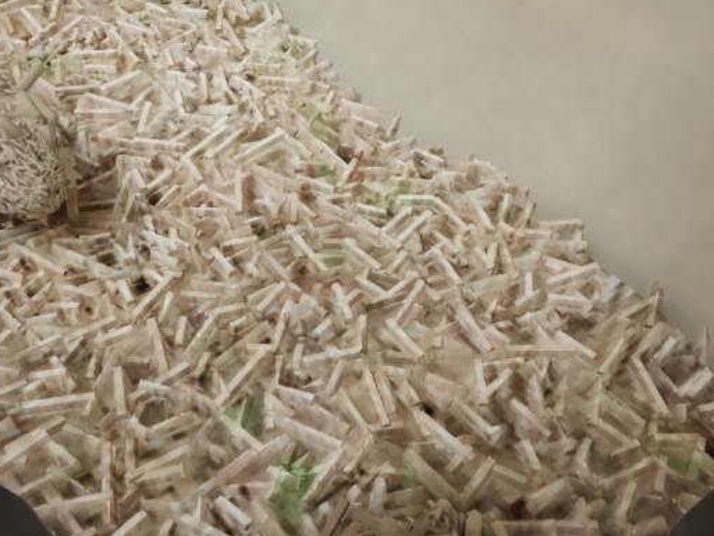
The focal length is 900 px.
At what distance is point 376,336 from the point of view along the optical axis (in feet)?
0.39

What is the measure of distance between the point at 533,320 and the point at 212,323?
42 mm

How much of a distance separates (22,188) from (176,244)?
22 millimetres

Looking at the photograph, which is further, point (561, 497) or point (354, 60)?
point (354, 60)

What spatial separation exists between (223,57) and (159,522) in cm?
8.6

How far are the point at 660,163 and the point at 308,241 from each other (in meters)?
0.05

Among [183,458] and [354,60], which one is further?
[354,60]

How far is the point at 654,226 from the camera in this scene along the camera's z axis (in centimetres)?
11.8

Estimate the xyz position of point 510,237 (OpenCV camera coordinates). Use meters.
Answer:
(0.022, -0.004, 0.128)

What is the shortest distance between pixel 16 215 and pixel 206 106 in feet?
0.14

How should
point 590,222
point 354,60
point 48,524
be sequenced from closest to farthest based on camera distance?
point 48,524 < point 590,222 < point 354,60

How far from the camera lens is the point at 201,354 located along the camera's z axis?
0.376ft

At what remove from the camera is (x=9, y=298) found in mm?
119

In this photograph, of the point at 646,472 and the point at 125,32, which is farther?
the point at 125,32

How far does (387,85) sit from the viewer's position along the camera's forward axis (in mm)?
147

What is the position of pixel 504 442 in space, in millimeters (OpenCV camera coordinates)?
(18, 21, 108)

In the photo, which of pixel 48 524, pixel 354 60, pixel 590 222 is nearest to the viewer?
pixel 48 524

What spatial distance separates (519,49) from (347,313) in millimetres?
44

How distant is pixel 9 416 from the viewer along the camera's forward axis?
103mm

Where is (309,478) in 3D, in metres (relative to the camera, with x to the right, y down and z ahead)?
(-0.005, 0.024, 0.104)

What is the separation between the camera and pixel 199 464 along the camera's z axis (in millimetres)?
105

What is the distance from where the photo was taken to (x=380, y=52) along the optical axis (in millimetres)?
146

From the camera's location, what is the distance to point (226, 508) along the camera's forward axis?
0.325 ft
